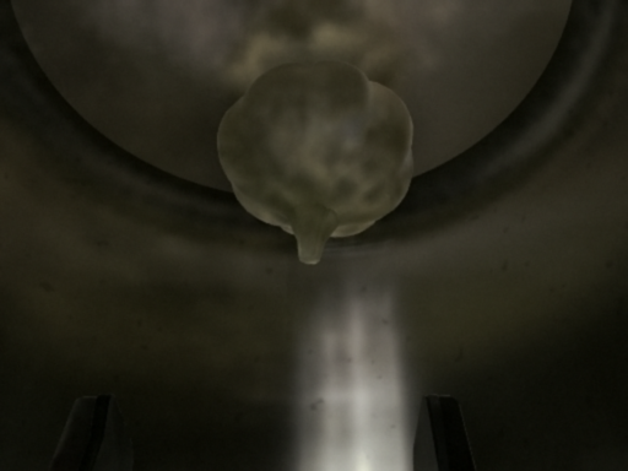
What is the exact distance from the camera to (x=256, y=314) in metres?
0.199

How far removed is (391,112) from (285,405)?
0.296 feet

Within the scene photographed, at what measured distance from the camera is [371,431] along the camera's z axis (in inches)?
7.01

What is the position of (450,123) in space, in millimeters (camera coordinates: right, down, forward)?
(38, -32, 178)

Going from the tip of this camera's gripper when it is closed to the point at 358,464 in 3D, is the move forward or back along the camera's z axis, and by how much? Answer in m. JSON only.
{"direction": "forward", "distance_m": 0.046}

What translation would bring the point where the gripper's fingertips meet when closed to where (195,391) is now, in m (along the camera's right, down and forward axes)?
(-0.025, 0.010, 0.053)

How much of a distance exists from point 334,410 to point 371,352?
2.0 centimetres

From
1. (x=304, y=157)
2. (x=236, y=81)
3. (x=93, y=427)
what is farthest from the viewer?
(x=236, y=81)

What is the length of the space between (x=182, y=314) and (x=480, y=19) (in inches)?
4.59

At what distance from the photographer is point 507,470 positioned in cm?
15.7

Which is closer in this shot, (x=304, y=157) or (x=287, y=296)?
(x=304, y=157)

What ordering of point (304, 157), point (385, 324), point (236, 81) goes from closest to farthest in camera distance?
point (304, 157)
point (236, 81)
point (385, 324)

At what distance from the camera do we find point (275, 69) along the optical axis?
15.0cm

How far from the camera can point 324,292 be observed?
20.4 centimetres

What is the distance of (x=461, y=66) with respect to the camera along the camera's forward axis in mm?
161

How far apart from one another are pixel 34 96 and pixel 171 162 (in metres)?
0.042

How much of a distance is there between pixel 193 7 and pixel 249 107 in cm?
2.6

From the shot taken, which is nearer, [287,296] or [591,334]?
[591,334]

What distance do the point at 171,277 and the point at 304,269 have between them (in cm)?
4.3

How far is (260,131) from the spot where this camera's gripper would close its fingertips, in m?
0.061

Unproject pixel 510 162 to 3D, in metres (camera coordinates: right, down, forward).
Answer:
(0.058, -0.021, 0.186)

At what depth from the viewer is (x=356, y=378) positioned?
187mm

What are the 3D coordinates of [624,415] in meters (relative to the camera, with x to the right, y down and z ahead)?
(0.068, 0.039, 0.138)

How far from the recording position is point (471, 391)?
0.562 ft

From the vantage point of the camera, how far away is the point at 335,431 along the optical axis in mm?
180

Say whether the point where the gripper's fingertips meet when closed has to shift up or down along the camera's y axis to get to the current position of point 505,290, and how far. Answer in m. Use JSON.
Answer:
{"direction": "up", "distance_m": 0.020}

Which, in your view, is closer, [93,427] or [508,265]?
[93,427]
